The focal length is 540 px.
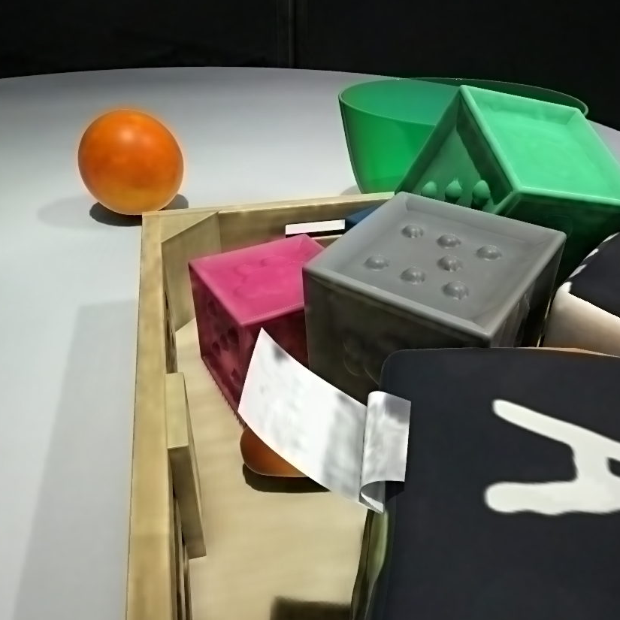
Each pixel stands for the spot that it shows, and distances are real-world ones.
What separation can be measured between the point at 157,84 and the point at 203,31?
24.7 centimetres

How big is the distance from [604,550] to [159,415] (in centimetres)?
10.7

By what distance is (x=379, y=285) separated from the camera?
0.473ft

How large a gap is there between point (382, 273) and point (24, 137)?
0.552 metres

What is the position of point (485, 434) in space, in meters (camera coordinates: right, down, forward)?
(0.031, 0.022, 0.095)

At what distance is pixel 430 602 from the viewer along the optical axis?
7.2 centimetres

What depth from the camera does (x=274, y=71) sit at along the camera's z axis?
3.008ft

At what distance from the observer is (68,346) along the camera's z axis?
25.9 cm

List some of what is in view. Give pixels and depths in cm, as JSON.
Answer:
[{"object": "orange ball", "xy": [142, 165], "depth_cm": 35.2}]

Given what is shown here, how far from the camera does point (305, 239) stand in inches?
9.10

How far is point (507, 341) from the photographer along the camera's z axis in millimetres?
147

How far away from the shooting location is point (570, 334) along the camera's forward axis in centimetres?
14.8

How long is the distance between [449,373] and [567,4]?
4.510 feet

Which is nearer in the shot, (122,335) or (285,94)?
(122,335)

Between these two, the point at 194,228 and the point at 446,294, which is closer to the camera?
the point at 446,294

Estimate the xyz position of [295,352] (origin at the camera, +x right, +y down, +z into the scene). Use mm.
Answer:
(-5, 15, 198)

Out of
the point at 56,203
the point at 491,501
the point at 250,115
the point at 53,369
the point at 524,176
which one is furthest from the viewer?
the point at 250,115

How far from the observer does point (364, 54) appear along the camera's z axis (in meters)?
1.099
